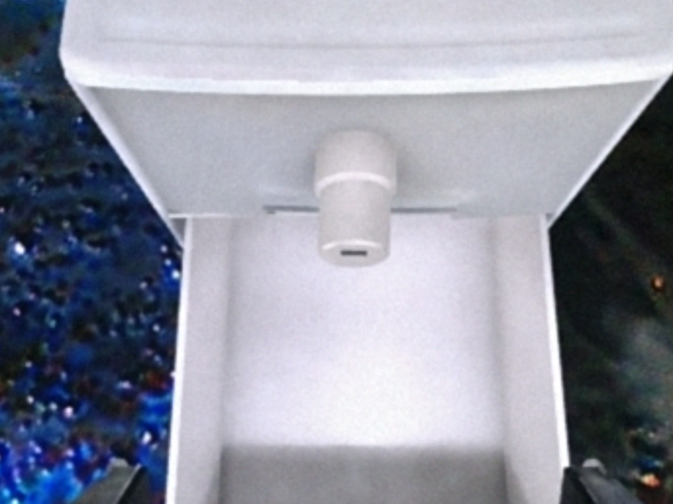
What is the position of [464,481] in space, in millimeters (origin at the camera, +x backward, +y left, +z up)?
(-315, -65, -117)

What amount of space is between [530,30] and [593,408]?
0.750 ft

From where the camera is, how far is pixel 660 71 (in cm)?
17.7

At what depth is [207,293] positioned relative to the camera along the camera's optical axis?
0.973ft

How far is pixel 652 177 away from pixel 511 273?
13.3 centimetres

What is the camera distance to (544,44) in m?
0.18

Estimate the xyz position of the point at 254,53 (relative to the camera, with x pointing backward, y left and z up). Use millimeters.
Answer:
(-176, 22, 52)

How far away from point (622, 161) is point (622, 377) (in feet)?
0.43

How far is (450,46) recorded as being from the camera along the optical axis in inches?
6.95

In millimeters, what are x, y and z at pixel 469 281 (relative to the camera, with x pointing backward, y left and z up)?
(-352, -74, -17)

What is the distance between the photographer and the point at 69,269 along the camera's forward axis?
366 mm

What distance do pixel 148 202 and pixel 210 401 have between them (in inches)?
5.36

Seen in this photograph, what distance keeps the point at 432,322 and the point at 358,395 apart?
5.6 cm

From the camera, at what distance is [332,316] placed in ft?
1.14

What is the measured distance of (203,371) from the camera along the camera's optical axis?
285mm

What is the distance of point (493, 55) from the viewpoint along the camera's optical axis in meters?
0.17

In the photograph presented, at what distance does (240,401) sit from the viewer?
13.03 inches
